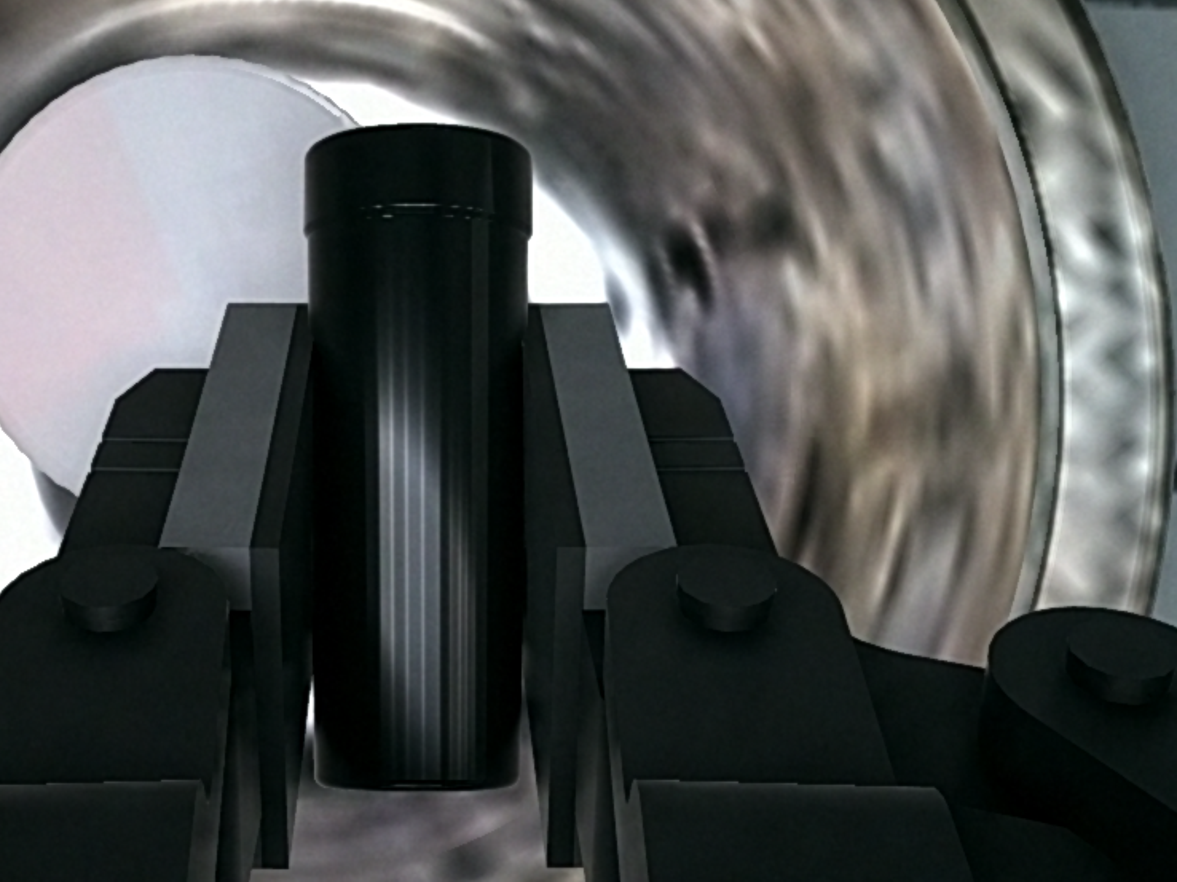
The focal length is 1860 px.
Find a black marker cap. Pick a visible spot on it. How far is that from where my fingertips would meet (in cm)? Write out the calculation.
Where the fingertips would meet: pixel (417, 464), depth ≈ 13.4 cm
Black marker cap: pixel (396, 685), depth ≈ 11.9 cm
Ahead = object depth - fingertip depth = 11.9 - 13.4 = -1.5 cm
Right of the fingertips ≈ -0.1 cm
Down from the fingertips ≈ 1.2 cm
Straight-line distance = √(ahead² + right² + down²) = √((-1.5)² + (-0.1)² + 1.2²) = 1.9 cm
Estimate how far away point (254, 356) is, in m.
0.125
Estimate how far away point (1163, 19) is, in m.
0.185
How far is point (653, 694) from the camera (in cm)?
8.8
